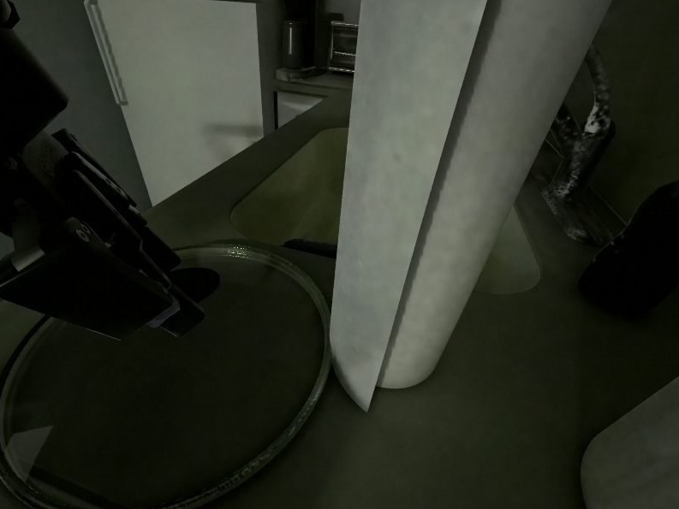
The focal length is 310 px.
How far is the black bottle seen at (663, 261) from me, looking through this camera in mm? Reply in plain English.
Close to 277 mm.
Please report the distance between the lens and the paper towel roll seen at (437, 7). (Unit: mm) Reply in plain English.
About 83 mm.
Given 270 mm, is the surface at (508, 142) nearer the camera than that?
yep
